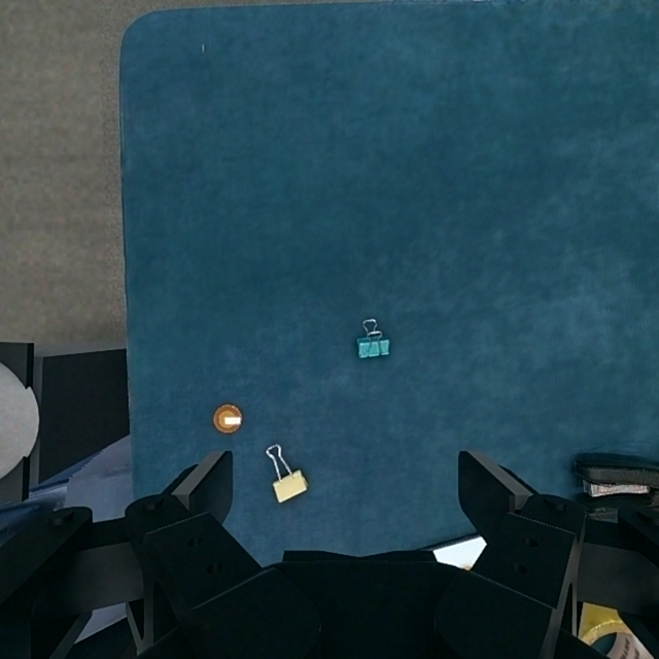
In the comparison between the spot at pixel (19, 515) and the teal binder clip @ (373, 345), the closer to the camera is the teal binder clip @ (373, 345).
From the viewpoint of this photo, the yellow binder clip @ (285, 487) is 37.4 centimeters away.
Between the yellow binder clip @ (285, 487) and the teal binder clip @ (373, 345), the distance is 17.9 centimeters.
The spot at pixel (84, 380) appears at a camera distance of 45.1 centimeters.
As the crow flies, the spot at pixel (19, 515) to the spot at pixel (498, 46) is 82.7 centimeters.
